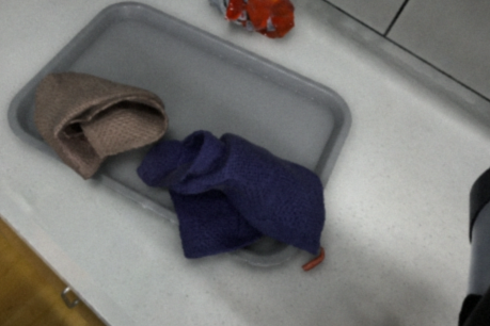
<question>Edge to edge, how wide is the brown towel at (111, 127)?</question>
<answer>128 millimeters</answer>
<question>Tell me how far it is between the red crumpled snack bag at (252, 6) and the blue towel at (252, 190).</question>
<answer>336 millimeters</answer>
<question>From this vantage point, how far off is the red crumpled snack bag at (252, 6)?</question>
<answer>681 millimeters</answer>
